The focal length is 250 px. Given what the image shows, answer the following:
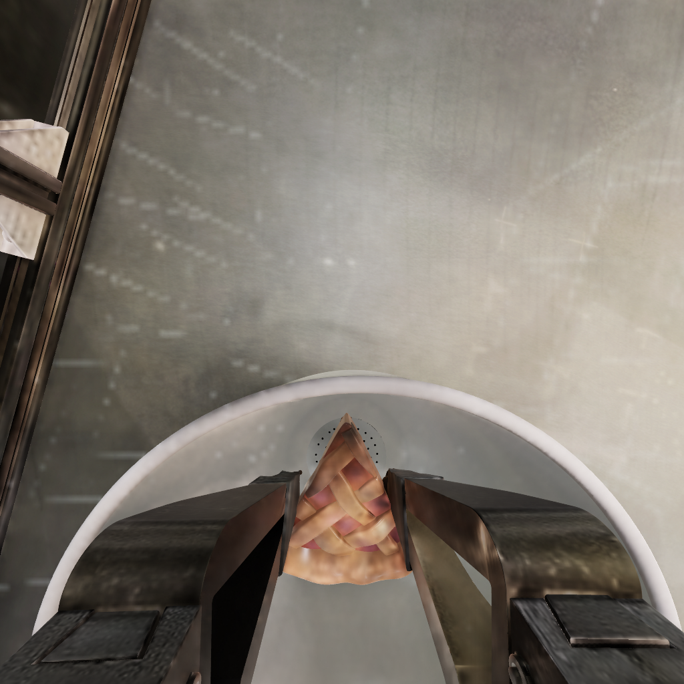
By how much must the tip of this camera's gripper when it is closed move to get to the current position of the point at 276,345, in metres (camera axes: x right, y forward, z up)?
(-0.041, 0.044, 0.059)

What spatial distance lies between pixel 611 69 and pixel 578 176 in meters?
0.071

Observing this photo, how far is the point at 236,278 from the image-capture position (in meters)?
0.158

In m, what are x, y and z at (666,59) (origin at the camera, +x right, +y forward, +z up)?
(0.204, 0.157, 0.178)

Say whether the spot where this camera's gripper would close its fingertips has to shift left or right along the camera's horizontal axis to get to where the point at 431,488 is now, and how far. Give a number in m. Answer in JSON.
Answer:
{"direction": "right", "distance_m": 0.024}

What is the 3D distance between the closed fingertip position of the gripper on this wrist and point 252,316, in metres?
0.106

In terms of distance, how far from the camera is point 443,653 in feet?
0.188

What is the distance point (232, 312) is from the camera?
0.518ft

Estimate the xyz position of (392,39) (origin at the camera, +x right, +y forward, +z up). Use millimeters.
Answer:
(32, 158, 192)

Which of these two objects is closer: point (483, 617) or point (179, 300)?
point (483, 617)

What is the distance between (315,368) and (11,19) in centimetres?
24.5

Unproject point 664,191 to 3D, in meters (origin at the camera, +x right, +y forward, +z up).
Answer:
(0.202, 0.156, 0.094)

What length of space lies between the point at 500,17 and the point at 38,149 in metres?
0.280

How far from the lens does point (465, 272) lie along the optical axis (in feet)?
0.515

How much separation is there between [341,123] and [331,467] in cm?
19.7

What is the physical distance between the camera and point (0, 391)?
14.0 cm

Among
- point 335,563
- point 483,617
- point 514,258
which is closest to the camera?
point 483,617

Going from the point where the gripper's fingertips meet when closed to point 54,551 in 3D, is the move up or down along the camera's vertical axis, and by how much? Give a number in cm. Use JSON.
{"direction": "down", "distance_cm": 7.1}

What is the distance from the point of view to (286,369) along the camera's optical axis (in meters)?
0.157

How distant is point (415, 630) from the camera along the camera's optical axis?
3.94 inches

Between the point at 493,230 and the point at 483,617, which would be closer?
the point at 483,617

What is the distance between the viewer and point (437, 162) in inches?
6.20

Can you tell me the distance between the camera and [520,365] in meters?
0.156

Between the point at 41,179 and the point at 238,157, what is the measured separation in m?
0.101

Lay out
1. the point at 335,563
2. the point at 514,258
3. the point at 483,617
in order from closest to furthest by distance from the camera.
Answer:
the point at 483,617
the point at 335,563
the point at 514,258

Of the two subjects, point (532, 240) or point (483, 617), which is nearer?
point (483, 617)

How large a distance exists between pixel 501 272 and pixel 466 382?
0.073 m
